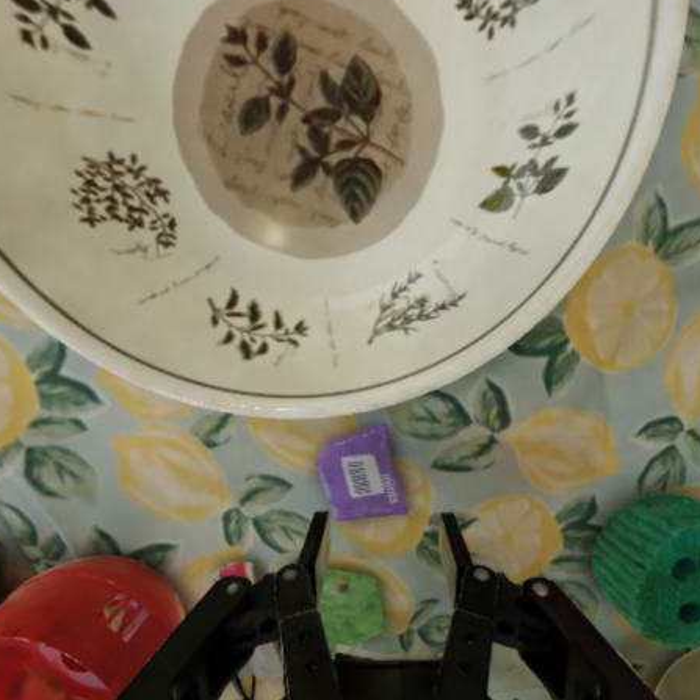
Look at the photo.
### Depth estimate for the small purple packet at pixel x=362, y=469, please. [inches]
It's about 9.4 in away.

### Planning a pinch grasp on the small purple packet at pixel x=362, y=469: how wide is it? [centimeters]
About 4.9 cm across.

